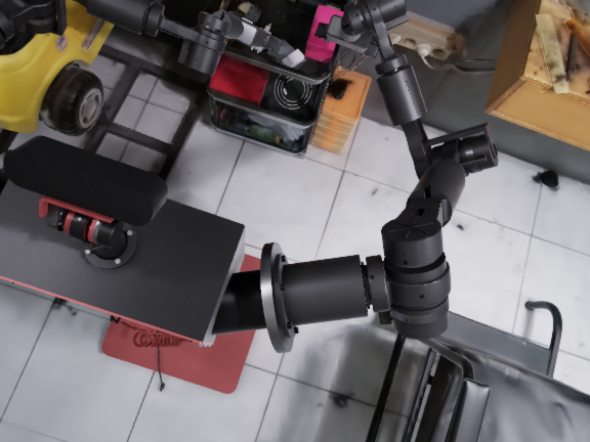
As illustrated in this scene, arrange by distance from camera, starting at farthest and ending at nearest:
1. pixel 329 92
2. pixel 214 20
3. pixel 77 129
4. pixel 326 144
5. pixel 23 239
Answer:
pixel 326 144
pixel 329 92
pixel 77 129
pixel 214 20
pixel 23 239

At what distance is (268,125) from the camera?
6.347ft

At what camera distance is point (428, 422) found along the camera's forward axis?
1.23 meters

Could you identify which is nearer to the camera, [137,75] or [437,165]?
[437,165]

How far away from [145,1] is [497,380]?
113.6 centimetres

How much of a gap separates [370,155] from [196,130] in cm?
68.8

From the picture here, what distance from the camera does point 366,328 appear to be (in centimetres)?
182.8

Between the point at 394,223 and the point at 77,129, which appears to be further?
the point at 77,129

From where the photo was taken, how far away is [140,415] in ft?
5.51

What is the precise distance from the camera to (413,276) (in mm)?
689

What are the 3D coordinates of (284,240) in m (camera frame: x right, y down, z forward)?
(-0.039, 0.075, 1.876)

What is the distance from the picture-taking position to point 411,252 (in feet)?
2.22

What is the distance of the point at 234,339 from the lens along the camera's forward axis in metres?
1.73

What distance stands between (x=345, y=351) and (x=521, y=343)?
0.59 m

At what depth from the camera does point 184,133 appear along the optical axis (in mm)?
1894

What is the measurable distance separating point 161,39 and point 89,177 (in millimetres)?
1690

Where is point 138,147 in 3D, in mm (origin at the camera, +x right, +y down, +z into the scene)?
(-586, -275, 1906)
